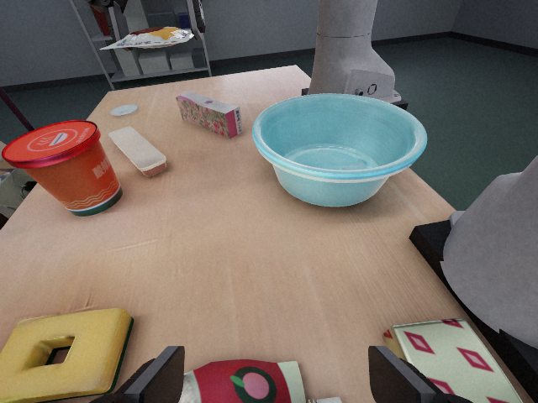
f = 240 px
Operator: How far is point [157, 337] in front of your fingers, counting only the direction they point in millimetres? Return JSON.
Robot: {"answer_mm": 133}
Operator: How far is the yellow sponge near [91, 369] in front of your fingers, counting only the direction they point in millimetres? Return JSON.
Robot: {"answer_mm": 92}
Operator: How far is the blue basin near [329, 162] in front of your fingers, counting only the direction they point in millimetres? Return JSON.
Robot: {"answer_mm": 296}
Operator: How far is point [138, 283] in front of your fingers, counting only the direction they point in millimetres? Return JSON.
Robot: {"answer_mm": 171}
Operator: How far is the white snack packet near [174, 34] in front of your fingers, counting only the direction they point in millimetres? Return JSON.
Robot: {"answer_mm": 102}
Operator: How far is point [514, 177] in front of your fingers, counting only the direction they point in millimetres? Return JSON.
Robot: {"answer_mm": 82}
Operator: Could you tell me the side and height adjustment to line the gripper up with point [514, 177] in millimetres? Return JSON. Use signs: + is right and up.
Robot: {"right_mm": 213, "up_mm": 111}
